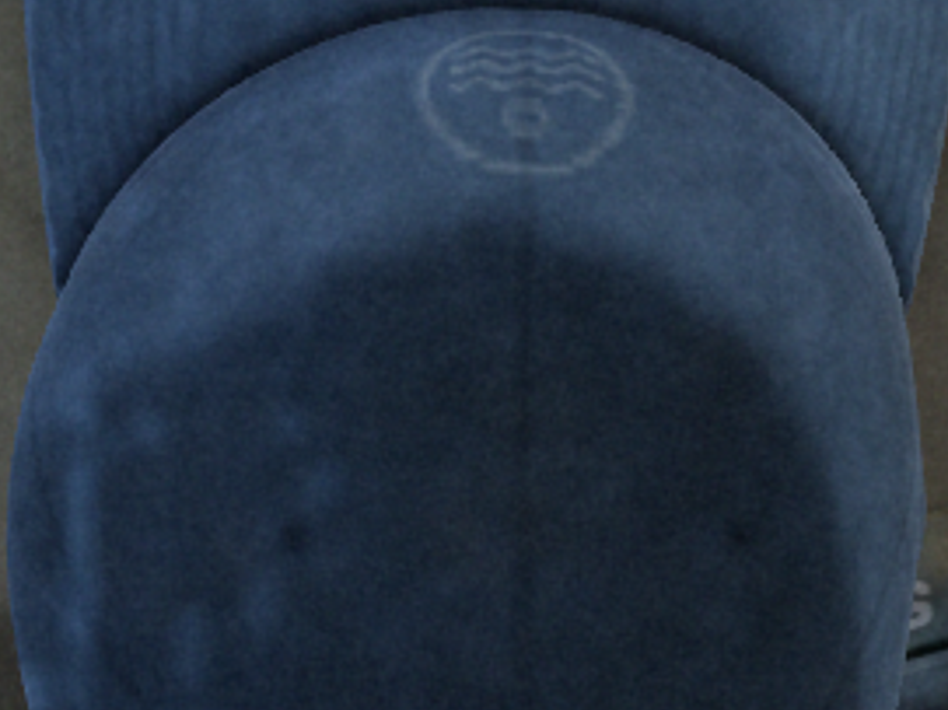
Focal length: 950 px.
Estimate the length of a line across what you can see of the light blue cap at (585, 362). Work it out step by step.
Real size ≈ 12.0 cm
Opposite edges: (38, 351), (912, 369)
Apparent size = √((912 - 38)² + (369 - 351)²) = 874 px
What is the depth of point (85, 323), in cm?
12.7
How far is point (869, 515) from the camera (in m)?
0.12
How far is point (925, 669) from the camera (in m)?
0.24
